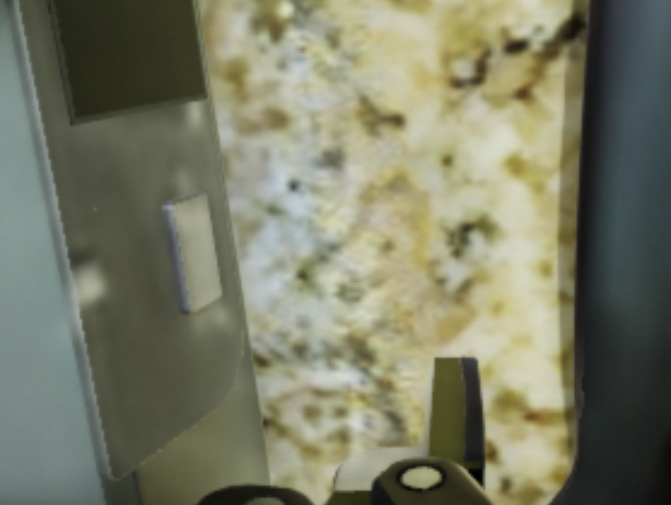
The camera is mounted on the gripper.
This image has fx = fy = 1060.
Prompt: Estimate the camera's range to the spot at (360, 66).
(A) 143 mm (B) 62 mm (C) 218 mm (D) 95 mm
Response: (C) 218 mm

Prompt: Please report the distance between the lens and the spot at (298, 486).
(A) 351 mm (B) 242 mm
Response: (B) 242 mm

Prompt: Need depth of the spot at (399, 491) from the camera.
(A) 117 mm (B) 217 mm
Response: (A) 117 mm

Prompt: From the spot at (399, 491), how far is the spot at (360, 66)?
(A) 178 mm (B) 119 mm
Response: (B) 119 mm

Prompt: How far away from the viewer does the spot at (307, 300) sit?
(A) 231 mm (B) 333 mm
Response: (A) 231 mm

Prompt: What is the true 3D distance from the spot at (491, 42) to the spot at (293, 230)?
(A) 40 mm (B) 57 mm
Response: (B) 57 mm

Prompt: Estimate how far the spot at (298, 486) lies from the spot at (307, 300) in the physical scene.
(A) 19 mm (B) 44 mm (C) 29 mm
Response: (B) 44 mm

